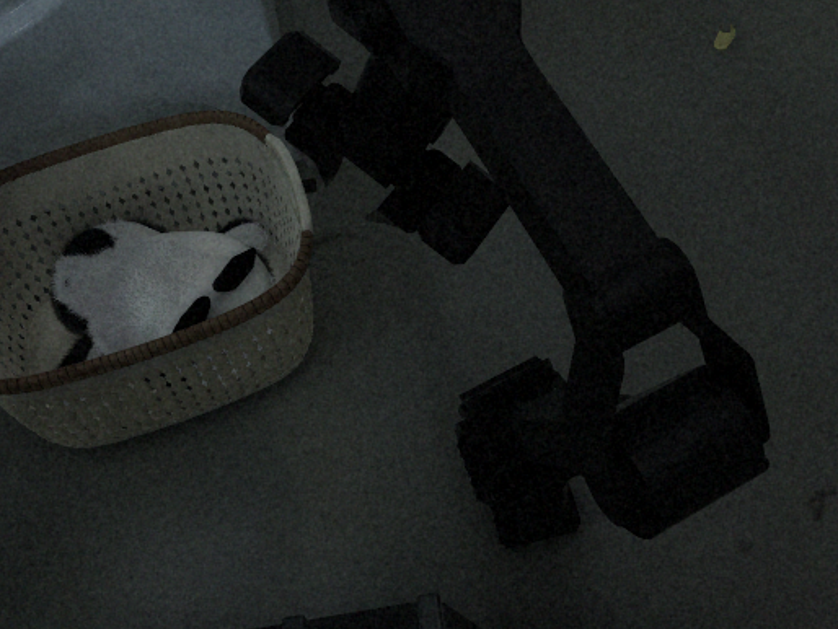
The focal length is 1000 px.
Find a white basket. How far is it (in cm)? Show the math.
Pixel: (20, 191)
Edges: (74, 143), (168, 424)
Size in the image = √((168 − 74)² + (424 − 143)²) = 296 px
Real size ≈ 25.7 cm
Depth = focal length × real size ÷ size in the image = 1000 × 25.7 ÷ 296 = 86.8 cm
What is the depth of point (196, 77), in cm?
90.1
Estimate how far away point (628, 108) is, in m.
1.082
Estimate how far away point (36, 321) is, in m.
0.940
